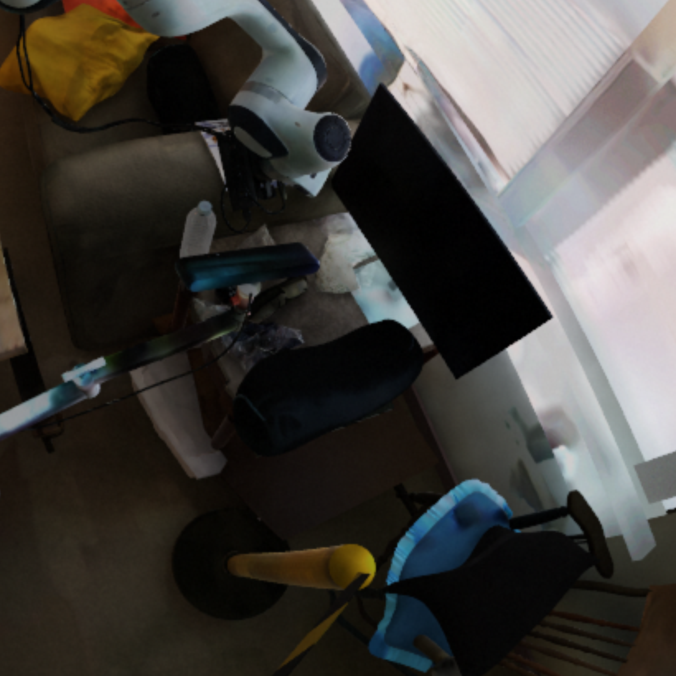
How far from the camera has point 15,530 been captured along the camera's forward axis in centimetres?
135.0

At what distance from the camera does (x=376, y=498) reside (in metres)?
1.807

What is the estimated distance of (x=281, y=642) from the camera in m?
1.503

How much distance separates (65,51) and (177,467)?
51.51 inches

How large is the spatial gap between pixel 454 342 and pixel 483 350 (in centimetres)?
8.7

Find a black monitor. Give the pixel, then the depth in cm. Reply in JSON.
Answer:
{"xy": [429, 271], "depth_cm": 112.4}

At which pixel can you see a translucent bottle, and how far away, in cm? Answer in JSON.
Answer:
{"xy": [198, 230], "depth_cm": 105.9}

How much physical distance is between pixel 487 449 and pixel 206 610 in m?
0.972

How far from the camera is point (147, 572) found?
57.20 inches

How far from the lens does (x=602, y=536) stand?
3.845 feet

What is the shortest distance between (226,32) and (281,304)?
2.793 feet

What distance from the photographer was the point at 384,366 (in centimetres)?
108.1

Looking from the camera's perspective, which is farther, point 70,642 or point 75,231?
point 70,642

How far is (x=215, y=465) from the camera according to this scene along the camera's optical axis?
144.0 centimetres

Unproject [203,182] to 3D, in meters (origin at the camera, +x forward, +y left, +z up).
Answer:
(1.125, 0.294, 0.338)

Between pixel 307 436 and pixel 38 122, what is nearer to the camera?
pixel 307 436

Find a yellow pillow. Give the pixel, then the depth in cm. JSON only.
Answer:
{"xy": [91, 56], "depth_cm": 132.4}

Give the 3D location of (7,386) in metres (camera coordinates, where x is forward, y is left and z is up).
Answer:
(1.502, 1.045, -0.176)

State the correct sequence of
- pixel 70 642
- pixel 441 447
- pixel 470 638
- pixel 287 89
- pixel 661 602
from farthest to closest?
pixel 441 447
pixel 70 642
pixel 661 602
pixel 470 638
pixel 287 89

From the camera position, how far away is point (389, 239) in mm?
1192

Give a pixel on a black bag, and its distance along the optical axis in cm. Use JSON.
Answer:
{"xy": [287, 417], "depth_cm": 95.4}
